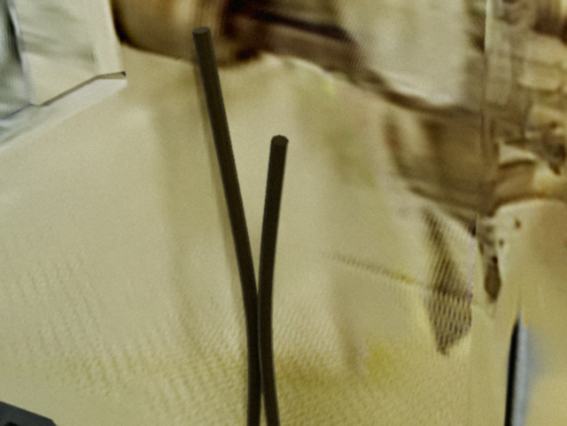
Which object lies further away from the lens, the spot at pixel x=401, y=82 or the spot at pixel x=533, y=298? the spot at pixel x=533, y=298
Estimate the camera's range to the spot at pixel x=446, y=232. 1160 millimetres
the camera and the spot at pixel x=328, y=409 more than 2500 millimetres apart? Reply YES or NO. NO
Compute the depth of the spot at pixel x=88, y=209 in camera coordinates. 706 millimetres
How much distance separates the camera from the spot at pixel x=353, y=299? 1041 millimetres
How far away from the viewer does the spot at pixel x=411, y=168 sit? 1047 millimetres
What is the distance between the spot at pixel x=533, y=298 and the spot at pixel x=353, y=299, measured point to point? 285 millimetres
